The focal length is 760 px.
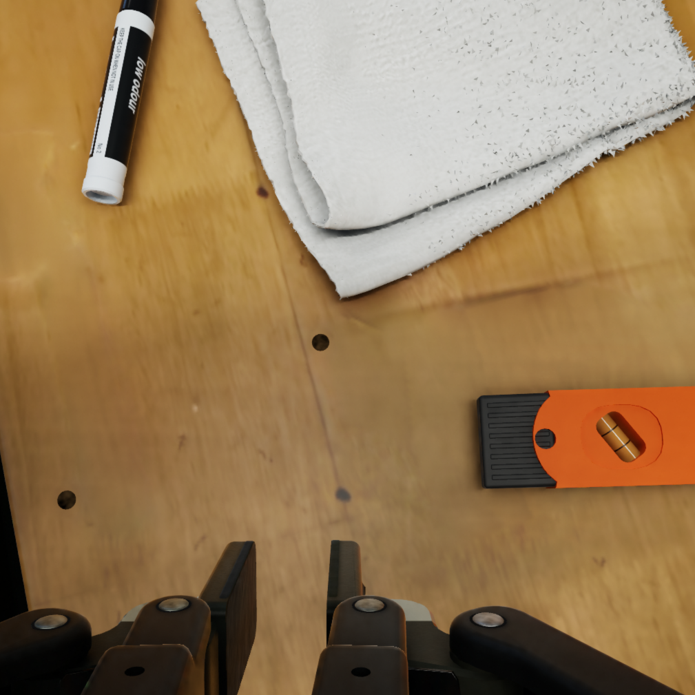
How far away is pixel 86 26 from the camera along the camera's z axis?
1.243ft

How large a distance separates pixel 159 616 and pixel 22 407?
24.9cm

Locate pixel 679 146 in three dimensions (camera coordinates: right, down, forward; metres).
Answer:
(0.159, -0.097, 0.364)

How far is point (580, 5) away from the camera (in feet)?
1.183

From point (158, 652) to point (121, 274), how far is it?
0.276 m

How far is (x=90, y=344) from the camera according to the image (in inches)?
13.66

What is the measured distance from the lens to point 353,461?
1.101 ft

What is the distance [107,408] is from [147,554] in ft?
0.219

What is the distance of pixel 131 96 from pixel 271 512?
0.664ft

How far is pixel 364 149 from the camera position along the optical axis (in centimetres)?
34.4

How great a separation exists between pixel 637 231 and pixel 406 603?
10.61 inches

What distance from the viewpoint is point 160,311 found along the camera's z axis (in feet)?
1.147

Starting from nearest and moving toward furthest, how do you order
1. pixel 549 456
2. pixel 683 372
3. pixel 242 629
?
pixel 242 629, pixel 549 456, pixel 683 372

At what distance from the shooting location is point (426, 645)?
4.84 inches

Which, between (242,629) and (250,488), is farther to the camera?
(250,488)

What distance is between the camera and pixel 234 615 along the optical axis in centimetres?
14.2

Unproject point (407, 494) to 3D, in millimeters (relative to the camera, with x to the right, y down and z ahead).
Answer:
(26, 64, 333)

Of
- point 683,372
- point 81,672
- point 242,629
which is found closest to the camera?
point 81,672

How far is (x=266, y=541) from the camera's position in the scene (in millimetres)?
329

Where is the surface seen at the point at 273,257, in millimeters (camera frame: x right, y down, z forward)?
(-34, -42, 354)

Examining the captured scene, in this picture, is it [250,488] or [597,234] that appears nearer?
[250,488]

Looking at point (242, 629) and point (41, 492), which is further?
point (41, 492)
